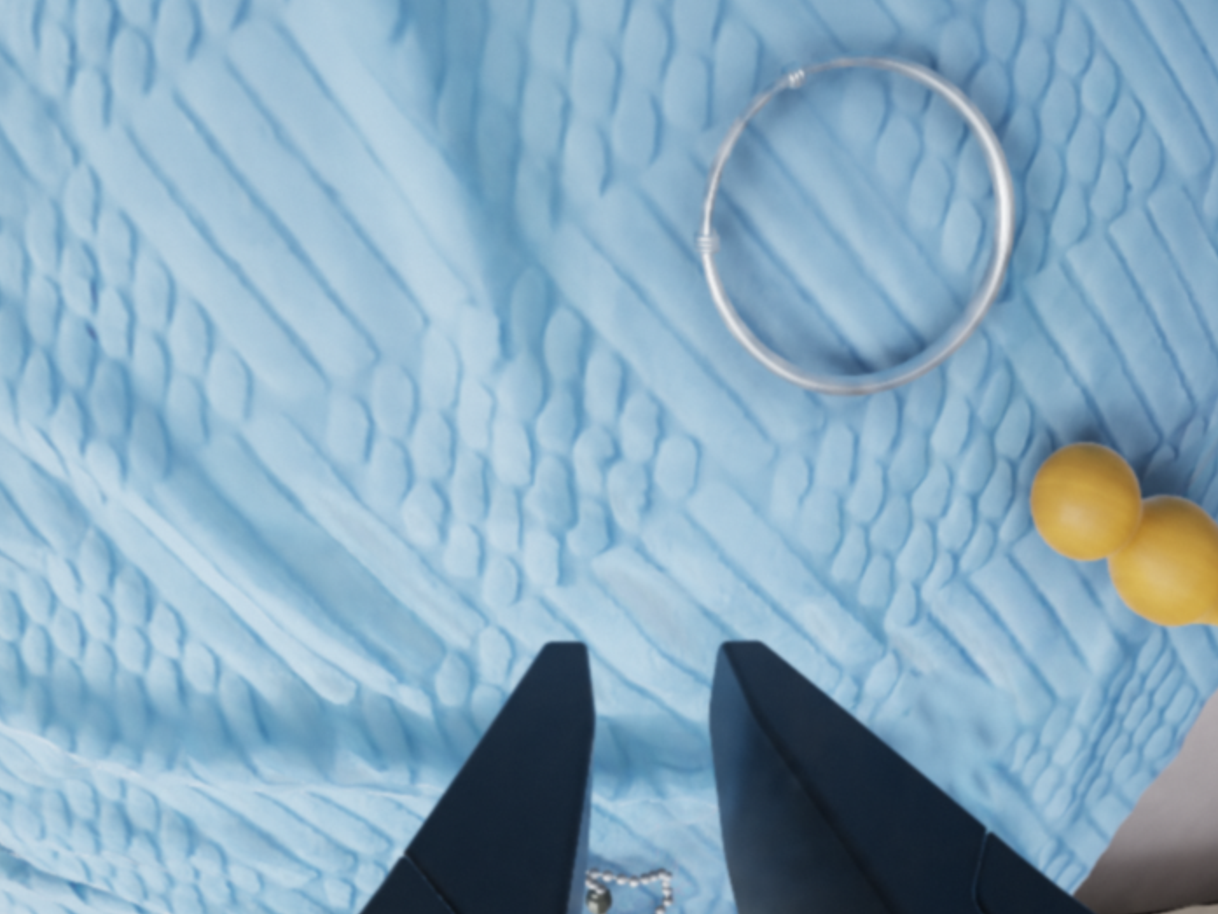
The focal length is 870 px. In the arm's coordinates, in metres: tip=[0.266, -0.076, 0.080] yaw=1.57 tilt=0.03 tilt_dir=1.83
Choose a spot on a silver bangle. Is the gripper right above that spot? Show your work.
Silver bangle: at (895, 63)
Going straight down, the gripper lands at: (580, 389)
Gap right in the image ≈ 0.057 m
Gap up in the image ≈ 0.067 m
Image right, in the arm's axes = (cos(yaw), sin(yaw)) = (cos(1.57), sin(1.57)) = (0.001, 1.000)
Image up, in the arm's axes = (-sin(yaw), cos(yaw)) = (-1.000, 0.001)
Move = gap right × image right + gap up × image up = 0.057 × (0.001, 1.000) + 0.067 × (-1.000, 0.001) = (-0.067, 0.057) m
Target = tip + move = (0.266, -0.076) + (-0.067, 0.057) = (0.199, -0.019) m
Distance to move = √((-0.067)² + 0.057²) = 0.088 m
Lined up (within 0.02 m)? 0.088 ≥ 0.02, so no
